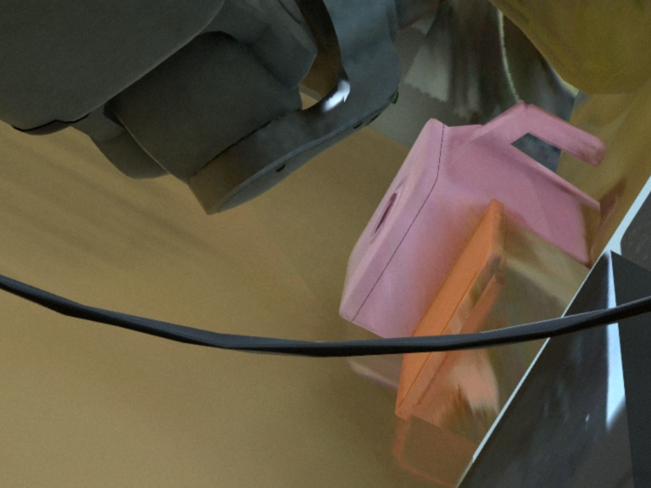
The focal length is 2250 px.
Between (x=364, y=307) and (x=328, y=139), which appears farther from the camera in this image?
(x=364, y=307)

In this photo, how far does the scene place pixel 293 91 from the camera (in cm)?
93.7

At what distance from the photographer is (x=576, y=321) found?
23.40 inches

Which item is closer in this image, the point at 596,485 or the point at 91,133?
the point at 596,485

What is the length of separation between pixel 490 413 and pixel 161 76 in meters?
0.315

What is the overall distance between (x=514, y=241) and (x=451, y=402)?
0.086 meters

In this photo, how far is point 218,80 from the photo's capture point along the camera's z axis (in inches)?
35.30

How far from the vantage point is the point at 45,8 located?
2.542 ft

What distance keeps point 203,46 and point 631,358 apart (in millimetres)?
250

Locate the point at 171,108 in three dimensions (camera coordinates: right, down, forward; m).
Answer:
(-0.061, -0.054, 0.899)

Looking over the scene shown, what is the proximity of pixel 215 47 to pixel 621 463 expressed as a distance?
0.984ft

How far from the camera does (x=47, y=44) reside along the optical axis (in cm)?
79.6

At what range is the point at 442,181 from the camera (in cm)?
116.8

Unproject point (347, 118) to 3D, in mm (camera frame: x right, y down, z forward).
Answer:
(9, -52, 937)

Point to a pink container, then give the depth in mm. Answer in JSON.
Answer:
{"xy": [554, 200], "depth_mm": 1192}

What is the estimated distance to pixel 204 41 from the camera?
894 mm

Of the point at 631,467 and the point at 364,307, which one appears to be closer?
the point at 631,467

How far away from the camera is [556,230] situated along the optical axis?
1182mm
